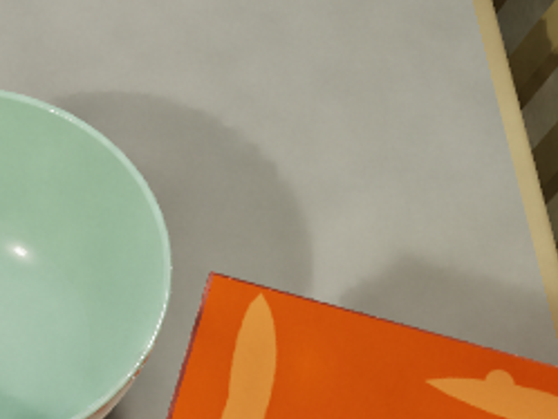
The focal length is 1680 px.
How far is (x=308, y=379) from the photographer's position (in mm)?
540

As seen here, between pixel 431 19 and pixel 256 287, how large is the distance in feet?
0.840

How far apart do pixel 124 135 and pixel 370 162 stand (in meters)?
0.106

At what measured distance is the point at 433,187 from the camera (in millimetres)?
720

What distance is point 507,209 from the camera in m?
0.719

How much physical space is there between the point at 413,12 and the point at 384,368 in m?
0.269

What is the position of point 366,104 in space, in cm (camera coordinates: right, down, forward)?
(3.8, -4.6, 73.9)

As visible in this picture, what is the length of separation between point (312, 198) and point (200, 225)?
50mm

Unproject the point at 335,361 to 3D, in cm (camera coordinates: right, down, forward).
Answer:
(1.8, 4.9, 54.6)

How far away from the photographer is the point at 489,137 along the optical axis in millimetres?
739

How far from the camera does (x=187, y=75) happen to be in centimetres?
73.3

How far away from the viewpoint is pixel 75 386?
2.044 feet

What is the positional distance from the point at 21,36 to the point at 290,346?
24.9 centimetres

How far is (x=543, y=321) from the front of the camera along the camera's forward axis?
69.0 cm

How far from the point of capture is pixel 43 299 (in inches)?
25.50

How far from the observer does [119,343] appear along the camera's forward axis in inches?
24.32

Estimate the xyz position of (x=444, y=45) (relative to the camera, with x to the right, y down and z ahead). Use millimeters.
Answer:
(75, -74, 765)
